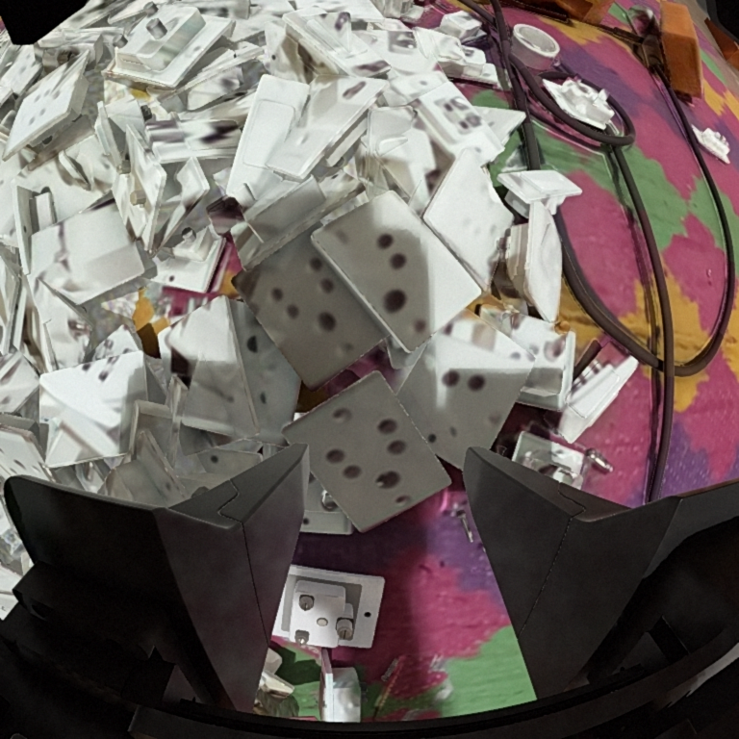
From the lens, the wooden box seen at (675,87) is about 21.4 cm away.
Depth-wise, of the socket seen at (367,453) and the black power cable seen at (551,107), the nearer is the socket.
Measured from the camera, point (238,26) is 12.1 cm away.
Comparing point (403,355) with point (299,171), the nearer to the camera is point (299,171).
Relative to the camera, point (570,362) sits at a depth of 17.1 cm.
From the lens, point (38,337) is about 12.5 cm away.
